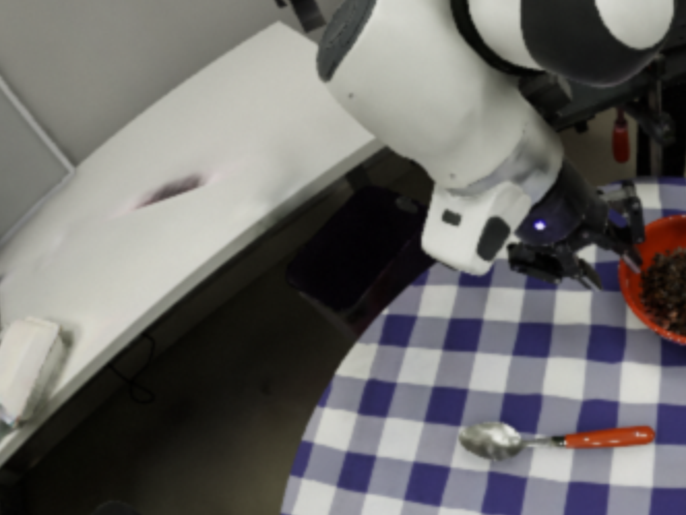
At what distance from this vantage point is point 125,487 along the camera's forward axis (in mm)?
1603

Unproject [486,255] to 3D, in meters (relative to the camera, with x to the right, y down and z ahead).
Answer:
(0.097, -0.002, 0.353)

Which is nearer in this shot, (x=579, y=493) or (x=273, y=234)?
(x=579, y=493)

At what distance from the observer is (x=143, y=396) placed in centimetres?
181.1

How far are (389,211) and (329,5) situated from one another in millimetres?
657

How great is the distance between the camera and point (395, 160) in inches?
74.14

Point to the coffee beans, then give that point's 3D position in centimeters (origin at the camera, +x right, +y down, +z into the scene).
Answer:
(672,305), at (34.0, 4.3, 47.8)

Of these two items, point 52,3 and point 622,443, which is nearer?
point 622,443

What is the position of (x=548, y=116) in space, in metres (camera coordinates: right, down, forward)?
(0.169, -0.123, 0.420)

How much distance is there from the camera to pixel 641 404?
452mm

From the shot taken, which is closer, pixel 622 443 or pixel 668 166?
pixel 622 443

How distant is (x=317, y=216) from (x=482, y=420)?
1415 mm

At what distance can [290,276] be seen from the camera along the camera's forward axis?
50.16 inches

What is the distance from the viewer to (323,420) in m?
0.597

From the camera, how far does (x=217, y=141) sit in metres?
1.093

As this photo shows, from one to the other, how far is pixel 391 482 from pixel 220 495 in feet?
3.633

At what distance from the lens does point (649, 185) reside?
0.603m

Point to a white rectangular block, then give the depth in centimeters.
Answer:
(5, 377), 81.7 centimeters

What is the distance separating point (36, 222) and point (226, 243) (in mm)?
800
